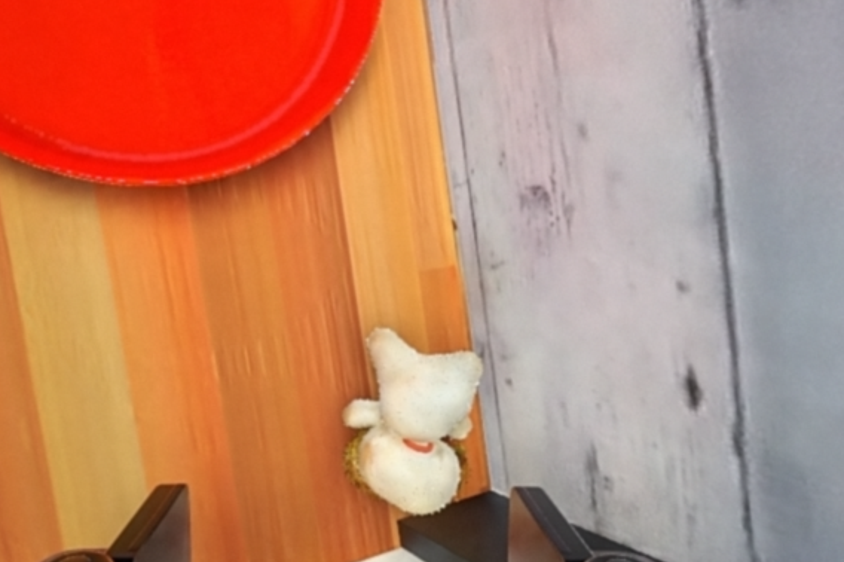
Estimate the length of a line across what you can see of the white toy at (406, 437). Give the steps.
Actual span ≈ 5.6 cm
Edge pixels: (389, 502), (429, 355)
Span in pixels = √((429 - 389)² + (502 - 355)²) = 152 px
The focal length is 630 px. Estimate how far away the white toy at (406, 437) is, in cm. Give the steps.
Depth = focal length × actual span / span in pixels = 630 × 5.6 / 152 = 23.2 cm
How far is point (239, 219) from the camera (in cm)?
23.4
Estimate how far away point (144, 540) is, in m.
0.12
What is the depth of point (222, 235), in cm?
23.2
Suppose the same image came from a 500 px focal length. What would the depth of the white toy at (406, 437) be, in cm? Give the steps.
Depth = focal length × actual span / span in pixels = 500 × 5.6 / 152 = 18.4 cm
